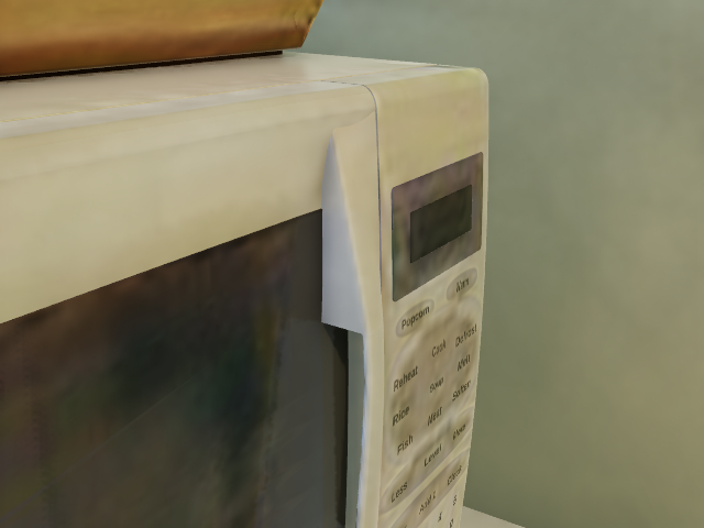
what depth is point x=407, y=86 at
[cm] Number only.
27.3
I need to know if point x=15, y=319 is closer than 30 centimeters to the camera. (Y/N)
Y
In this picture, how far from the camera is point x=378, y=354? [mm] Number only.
252
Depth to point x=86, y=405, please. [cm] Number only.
17.5
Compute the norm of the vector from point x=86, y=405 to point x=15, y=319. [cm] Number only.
2.8
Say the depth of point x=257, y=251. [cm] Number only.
22.2
